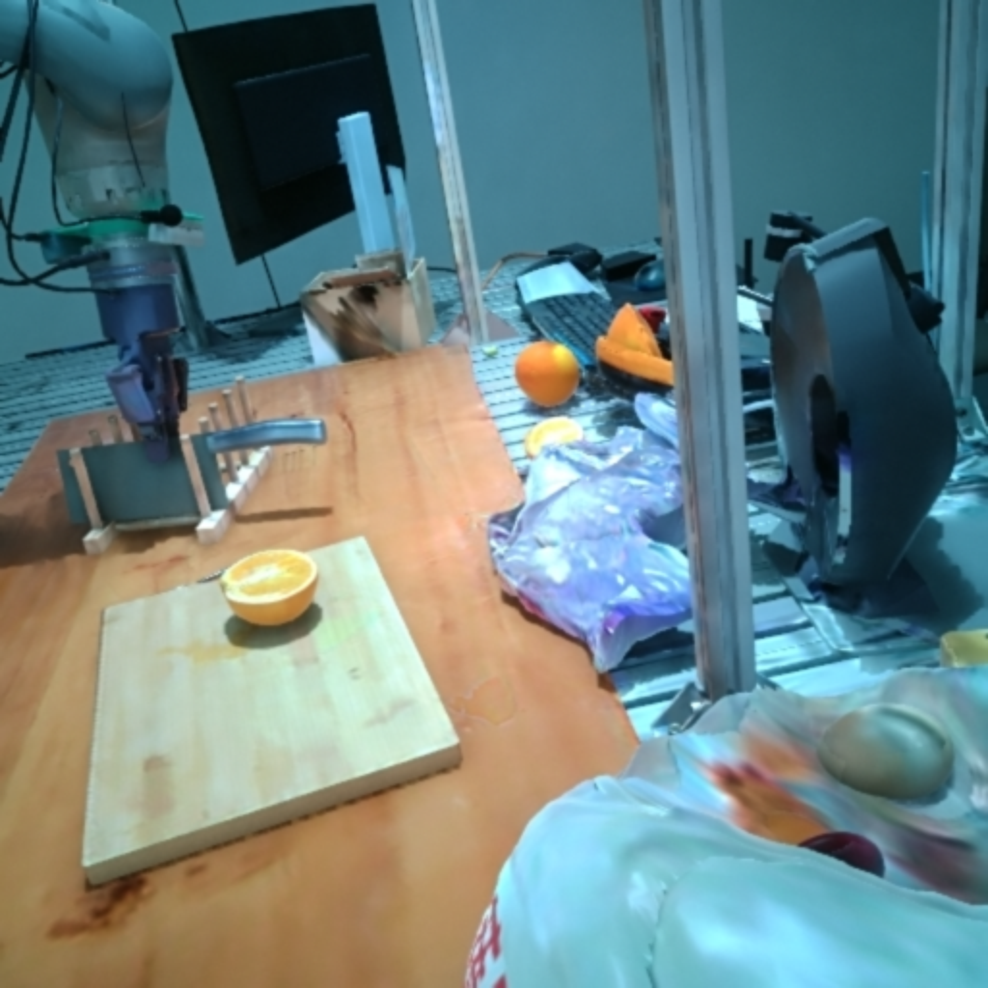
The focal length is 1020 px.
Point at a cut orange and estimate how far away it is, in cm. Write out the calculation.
Position in the image: (261, 560)
Edges: (218, 581), (299, 552)
Apparent size = √((299 - 218)² + (581 - 552)²) = 86 px
Physical size ≈ 6.9 cm
Distance from the camera = focal length × physical size / apparent size = 1020 × 6.9 / 86 = 81.8 cm
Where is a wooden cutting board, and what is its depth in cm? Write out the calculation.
Position in the image: (263, 703)
Edges: (90, 749), (412, 642)
Apparent size = √((412 - 90)² + (749 - 642)²) = 339 px
Physical size ≈ 23.9 cm
Distance from the camera = focal length × physical size / apparent size = 1020 × 23.9 / 339 = 71.9 cm
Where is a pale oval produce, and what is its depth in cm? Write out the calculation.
Position in the image: (909, 741)
Edges: (877, 796), (895, 704)
Apparent size = √((895 - 877)² + (796 - 704)²) = 94 px
Physical size ≈ 4.6 cm
Distance from the camera = focal length × physical size / apparent size = 1020 × 4.6 / 94 = 49.9 cm
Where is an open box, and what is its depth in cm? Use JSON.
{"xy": [363, 311], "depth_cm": 149.2}
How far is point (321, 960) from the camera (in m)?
0.55
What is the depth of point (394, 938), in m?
0.55
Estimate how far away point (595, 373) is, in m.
1.14
